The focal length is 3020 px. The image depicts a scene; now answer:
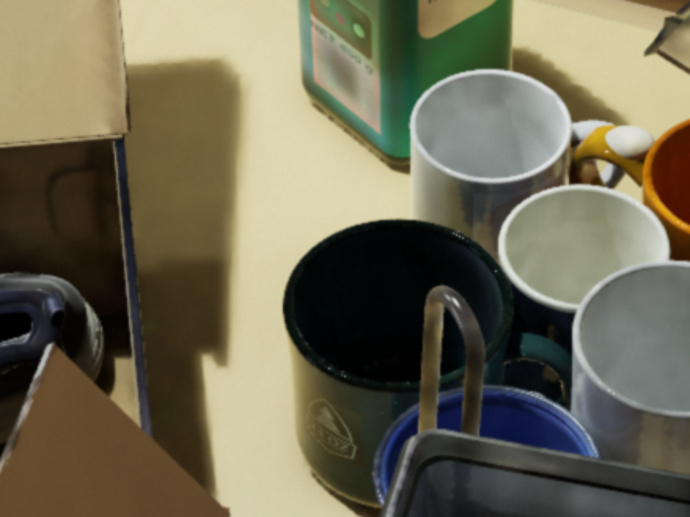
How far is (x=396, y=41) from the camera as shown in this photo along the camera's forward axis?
58.03 inches

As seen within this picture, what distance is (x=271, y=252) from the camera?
4.927 feet

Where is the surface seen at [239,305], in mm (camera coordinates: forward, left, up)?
(1478, 51, -23)

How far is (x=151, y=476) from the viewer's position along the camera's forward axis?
1019 mm

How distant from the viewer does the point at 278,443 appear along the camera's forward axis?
1418 mm

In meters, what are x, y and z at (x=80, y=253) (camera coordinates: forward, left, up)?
(1.434, 0.125, 0.002)

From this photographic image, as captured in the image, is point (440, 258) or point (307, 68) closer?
point (440, 258)

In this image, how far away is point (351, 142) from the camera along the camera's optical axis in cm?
155.4

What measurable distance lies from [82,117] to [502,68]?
0.255m

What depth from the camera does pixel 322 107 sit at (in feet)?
5.132

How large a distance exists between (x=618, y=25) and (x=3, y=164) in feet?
1.271

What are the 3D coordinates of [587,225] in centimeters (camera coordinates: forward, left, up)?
(141.5, -11.3, 1.5)

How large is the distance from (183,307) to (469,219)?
0.150 m

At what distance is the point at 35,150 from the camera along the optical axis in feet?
4.529

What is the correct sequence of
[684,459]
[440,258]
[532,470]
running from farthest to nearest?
[440,258]
[684,459]
[532,470]

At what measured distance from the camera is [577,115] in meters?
1.567

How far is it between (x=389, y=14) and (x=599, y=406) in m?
0.265

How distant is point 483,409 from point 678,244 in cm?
13.4

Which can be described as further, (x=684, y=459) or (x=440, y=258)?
(x=440, y=258)

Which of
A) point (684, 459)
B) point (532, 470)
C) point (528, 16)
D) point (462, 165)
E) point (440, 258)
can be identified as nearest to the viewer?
point (532, 470)

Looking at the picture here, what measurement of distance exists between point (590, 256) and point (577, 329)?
0.437 feet

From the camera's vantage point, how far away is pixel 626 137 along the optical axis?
142.6 cm
